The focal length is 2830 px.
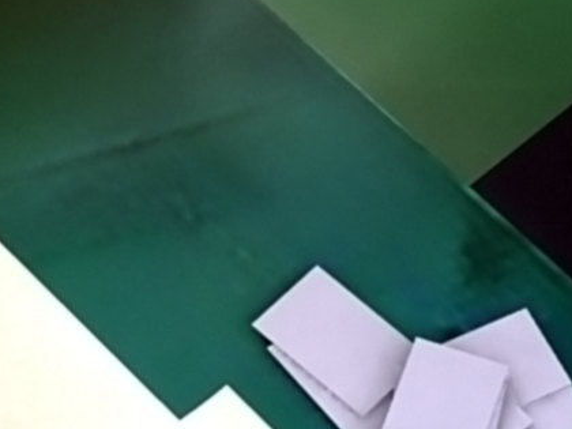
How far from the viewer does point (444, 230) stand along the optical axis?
1.62 m

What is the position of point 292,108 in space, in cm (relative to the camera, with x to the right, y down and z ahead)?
(0.4, -6.2, 166.2)

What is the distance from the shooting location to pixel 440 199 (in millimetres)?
1631

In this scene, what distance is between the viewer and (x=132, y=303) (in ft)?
5.21

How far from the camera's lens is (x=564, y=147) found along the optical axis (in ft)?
7.27

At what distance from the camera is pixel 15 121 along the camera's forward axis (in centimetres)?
165.1

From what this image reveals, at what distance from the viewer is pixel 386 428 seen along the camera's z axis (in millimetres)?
1525

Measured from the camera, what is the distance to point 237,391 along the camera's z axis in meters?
1.56

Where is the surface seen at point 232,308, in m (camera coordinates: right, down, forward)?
(-0.030, 0.053, 1.589)

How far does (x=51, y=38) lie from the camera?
1.68 meters

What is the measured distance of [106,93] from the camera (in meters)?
1.66

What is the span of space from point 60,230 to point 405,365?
0.21m

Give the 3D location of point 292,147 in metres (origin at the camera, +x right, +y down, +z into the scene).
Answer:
(0.004, -0.039, 1.647)
